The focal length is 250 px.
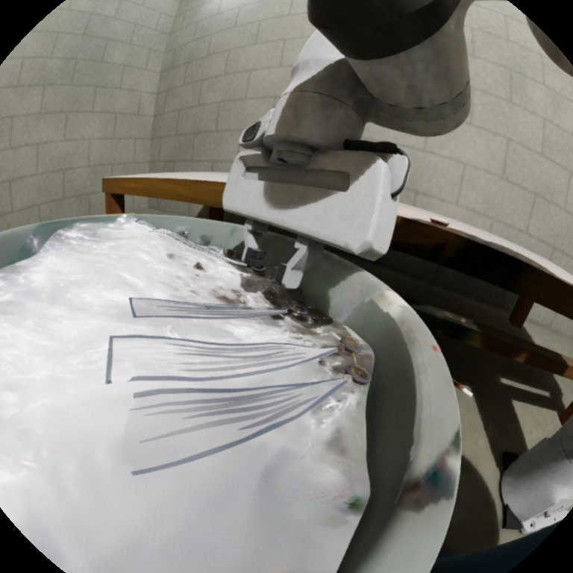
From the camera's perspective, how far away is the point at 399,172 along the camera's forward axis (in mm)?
147

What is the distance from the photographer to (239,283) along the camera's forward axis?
0.305 meters

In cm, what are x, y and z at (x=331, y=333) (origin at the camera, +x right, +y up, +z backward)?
(4.7, -4.9, -25.4)

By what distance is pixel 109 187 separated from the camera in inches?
27.40

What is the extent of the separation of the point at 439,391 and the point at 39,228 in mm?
549

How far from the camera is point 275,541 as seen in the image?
0.046 metres

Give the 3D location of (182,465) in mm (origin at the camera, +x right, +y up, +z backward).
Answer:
(-40, -68, -72)

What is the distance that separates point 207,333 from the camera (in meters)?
0.176

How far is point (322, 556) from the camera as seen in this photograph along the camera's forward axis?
0.039 meters

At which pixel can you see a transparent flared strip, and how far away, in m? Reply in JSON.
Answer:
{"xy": [215, 362], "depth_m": 0.132}

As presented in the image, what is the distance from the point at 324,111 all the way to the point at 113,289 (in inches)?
9.40

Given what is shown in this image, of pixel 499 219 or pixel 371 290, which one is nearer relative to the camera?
pixel 371 290

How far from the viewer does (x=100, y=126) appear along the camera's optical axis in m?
1.143

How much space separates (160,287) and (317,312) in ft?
0.614

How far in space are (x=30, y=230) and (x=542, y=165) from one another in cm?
171.3

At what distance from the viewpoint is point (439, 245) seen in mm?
340

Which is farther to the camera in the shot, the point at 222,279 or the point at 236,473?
the point at 222,279

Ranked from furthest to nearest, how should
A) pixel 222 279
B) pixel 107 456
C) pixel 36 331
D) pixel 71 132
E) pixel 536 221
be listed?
pixel 71 132
pixel 536 221
pixel 222 279
pixel 36 331
pixel 107 456
